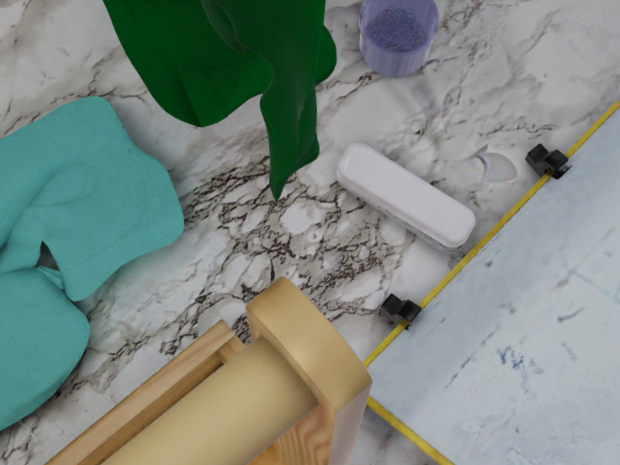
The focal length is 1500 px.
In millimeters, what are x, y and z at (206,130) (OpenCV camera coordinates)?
(-76, -75, 1109)

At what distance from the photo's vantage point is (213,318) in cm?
107.5

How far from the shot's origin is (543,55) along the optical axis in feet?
3.694

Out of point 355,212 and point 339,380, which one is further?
point 355,212

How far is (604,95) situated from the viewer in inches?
44.04

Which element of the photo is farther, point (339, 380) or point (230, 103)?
point (230, 103)

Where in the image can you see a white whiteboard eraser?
[355, 166]

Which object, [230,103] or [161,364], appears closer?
[230,103]

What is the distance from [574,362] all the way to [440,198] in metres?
0.159

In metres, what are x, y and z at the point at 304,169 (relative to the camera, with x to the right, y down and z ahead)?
(-0.004, -0.046, 1.102)

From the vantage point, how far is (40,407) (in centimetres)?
105.8

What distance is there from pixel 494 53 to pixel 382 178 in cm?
14.3

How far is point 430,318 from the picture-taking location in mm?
1043

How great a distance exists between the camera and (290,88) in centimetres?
76.5

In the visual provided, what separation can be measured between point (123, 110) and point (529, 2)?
12.44 inches

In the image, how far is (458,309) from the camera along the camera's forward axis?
3.403ft

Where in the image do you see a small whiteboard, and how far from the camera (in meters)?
(601, 279), 1.004 meters

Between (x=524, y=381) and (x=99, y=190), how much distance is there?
1.072ft

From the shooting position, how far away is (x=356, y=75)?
1.120 m
